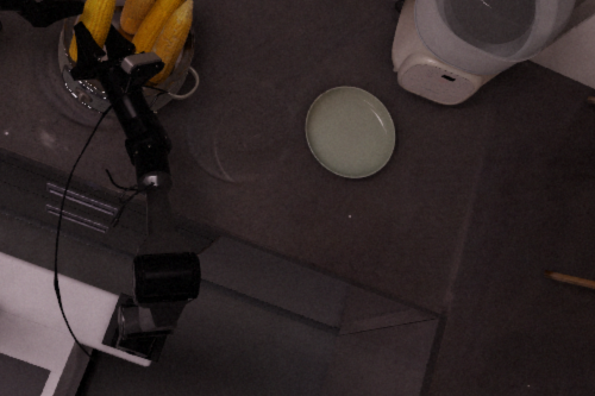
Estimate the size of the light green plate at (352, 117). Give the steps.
Actual size ≈ 19.6 cm
Edges: (350, 86), (350, 178)
Size in the image = 178 - 86 = 92 px
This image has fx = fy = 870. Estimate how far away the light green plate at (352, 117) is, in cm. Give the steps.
Depth = focal length × actual size / size in the image = 870 × 19.6 / 92 = 185.3 cm
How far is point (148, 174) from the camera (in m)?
1.381
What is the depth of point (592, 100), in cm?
200.8
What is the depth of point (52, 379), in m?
1.605
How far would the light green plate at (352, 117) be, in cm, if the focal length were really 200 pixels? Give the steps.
Depth = focal length × actual size / size in the image = 200 × 19.6 / 92 = 42.6 cm
